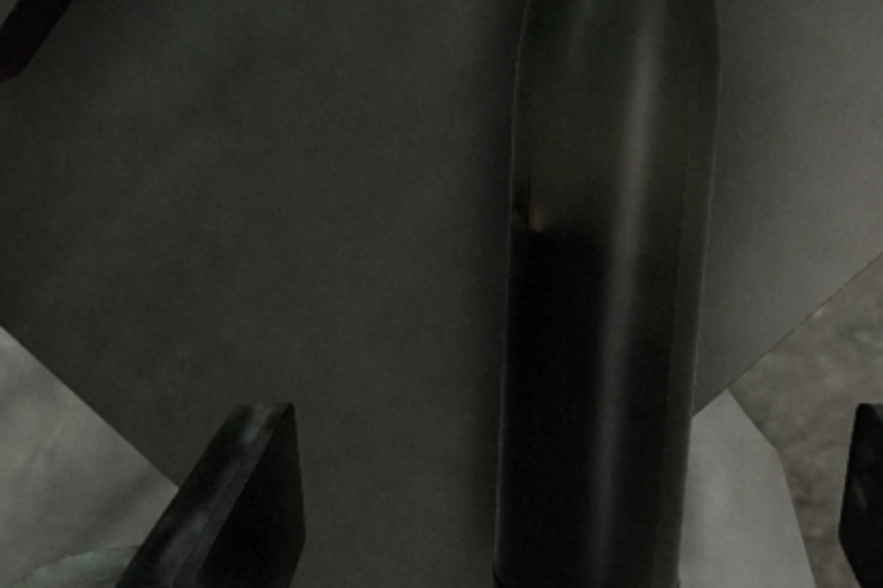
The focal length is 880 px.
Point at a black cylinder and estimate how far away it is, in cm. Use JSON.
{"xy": [589, 35], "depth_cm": 14.8}
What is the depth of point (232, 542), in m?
0.086
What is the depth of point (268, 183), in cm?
20.2
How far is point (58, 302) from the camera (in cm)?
21.7
